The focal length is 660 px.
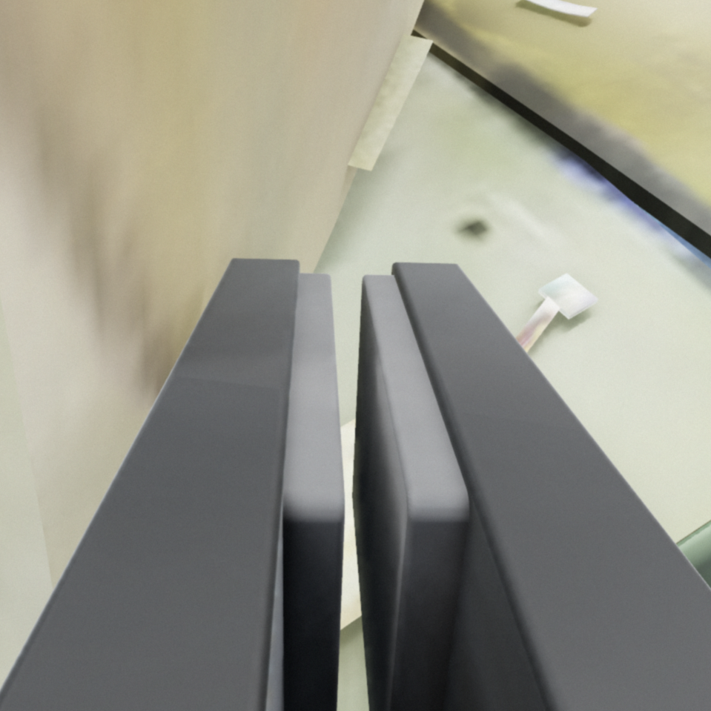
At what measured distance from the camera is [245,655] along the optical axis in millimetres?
22

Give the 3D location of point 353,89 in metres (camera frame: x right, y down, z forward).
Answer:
(0.000, -0.039, 0.098)

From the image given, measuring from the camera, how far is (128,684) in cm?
2.1

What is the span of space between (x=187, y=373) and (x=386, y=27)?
8.9cm

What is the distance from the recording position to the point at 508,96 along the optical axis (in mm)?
142

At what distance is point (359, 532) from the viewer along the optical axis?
0.209 feet

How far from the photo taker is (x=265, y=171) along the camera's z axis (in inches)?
2.82

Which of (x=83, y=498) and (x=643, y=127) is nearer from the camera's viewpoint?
(x=83, y=498)

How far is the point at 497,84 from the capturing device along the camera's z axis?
0.14m

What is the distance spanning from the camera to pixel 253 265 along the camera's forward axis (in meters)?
0.06

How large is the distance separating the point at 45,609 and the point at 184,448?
0.036 ft

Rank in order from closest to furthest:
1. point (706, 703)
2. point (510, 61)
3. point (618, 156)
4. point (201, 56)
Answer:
point (706, 703) → point (201, 56) → point (618, 156) → point (510, 61)

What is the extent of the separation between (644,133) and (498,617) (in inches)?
5.04

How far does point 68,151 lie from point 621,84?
0.441 feet

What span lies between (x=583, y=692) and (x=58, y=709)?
0.02 m

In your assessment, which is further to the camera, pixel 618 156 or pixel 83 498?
pixel 618 156

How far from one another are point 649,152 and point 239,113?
3.78 inches

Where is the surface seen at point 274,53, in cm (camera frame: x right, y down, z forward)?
(-0.8, -2.9, 6.4)

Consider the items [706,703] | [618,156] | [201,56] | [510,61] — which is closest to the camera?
[706,703]

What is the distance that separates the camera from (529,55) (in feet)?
0.49

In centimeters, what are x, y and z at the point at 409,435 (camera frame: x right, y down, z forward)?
(0.3, 0.5, 3.7)

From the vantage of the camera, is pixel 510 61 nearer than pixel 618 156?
No

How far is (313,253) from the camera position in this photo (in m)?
0.10
